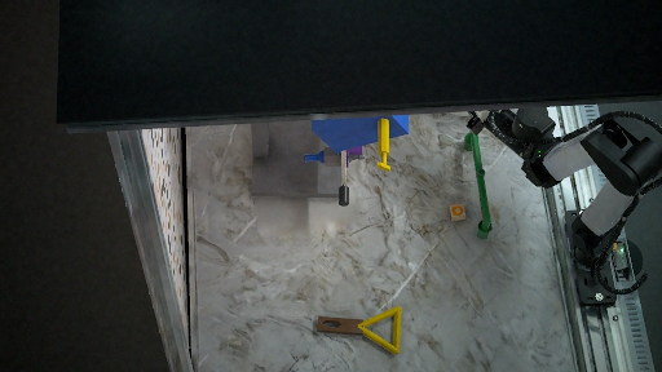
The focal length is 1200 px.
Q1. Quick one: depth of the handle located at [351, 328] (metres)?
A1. approximately 2.26 meters

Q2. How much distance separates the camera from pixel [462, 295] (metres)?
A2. approximately 2.31 meters

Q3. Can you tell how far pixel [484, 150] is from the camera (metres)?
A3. approximately 2.46 meters

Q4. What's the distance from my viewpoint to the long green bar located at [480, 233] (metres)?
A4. approximately 2.35 meters

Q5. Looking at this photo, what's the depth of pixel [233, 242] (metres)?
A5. approximately 2.35 meters

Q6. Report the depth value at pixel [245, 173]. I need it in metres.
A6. approximately 2.42 meters

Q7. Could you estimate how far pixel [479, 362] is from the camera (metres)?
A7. approximately 2.25 meters

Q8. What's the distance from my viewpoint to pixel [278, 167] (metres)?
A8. approximately 2.41 meters

